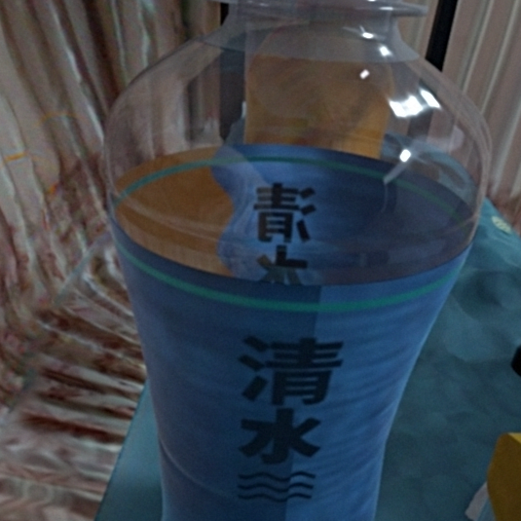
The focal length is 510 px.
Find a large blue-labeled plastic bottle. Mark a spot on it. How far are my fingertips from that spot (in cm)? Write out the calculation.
Where the fingertips would meet: pixel (237, 448), depth ≈ 9.4 cm
Large blue-labeled plastic bottle: pixel (257, 185), depth ≈ 8.3 cm
Ahead = object depth − fingertip depth = 8.3 − 9.4 = -1.1 cm
Right of the fingertips ≈ 0.4 cm
Down from the fingertips ≈ -4.6 cm
Total distance = √(ahead² + right² + down²) = √((-1.1)² + 0.4² + (-4.6)²) = 4.7 cm
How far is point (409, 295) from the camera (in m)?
0.100
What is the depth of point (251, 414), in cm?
11.5
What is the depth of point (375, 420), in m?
0.131
